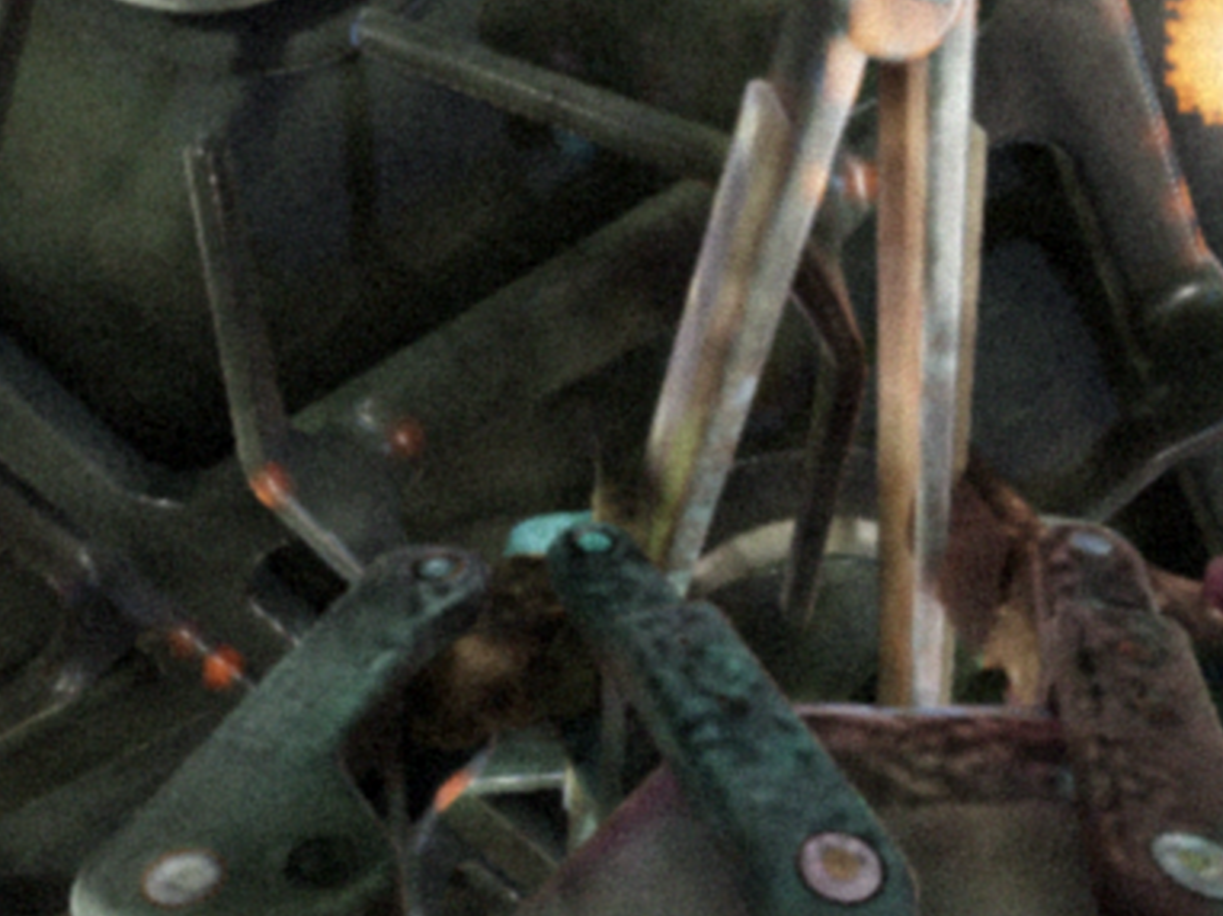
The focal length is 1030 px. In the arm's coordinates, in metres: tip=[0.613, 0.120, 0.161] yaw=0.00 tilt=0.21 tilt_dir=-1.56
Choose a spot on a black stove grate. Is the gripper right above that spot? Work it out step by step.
Black stove grate: at (472, 369)
Where the gripper would land: (730, 302)
Error right in the picture ≈ -0.054 m
Error up in the picture ≈ -0.001 m
Picture right, in the arm's axes = (cos(yaw), sin(yaw)) = (cos(0.00), sin(0.00)) = (1.000, 0.000)
Picture up, in the arm's axes = (-sin(yaw), cos(yaw)) = (0.000, 1.000)
Move = error right × picture right + error up × picture up = -0.054 × (1.000, 0.000) + (-0.001) × (0.000, 1.000) = (-0.054, -0.001) m
Goal = tip + move = (0.613, 0.120) + (-0.054, -0.001) = (0.559, 0.119) m
Length of the move = √((-0.054)² + (-0.001)²) = 0.054 m
Lined up (within 0.02 m)? 0.054 ≥ 0.02, so no
